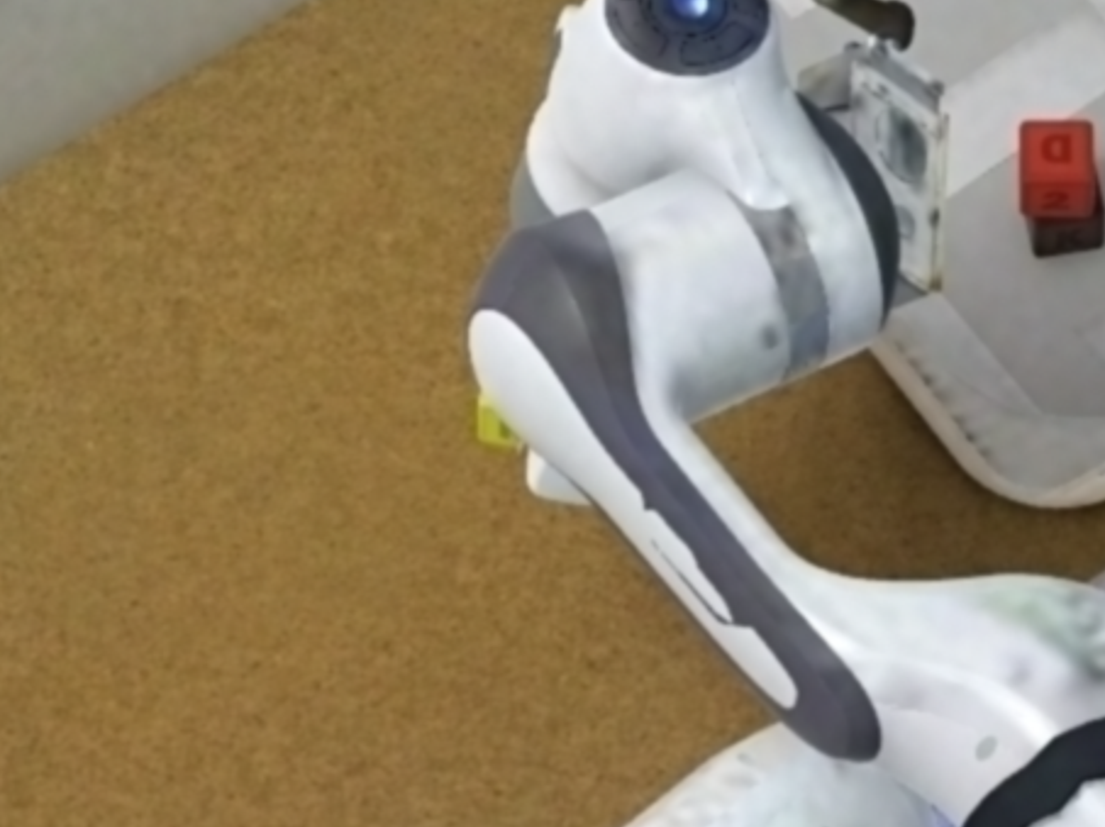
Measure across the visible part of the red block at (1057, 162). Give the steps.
Real size ≈ 4.5 cm
Edge pixels: (1057, 119), (1057, 216)
Apparent size = 216 - 119 = 97 px
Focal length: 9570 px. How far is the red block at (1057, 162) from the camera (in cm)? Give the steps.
Distance from the camera = focal length · real size / apparent size = 9570 · 4.5 / 97 = 444.0 cm
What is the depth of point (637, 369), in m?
3.838
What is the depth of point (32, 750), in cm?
432.9
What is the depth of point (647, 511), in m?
3.833
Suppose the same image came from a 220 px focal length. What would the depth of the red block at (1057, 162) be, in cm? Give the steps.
Distance from the camera = focal length · real size / apparent size = 220 · 4.5 / 97 = 10.2 cm
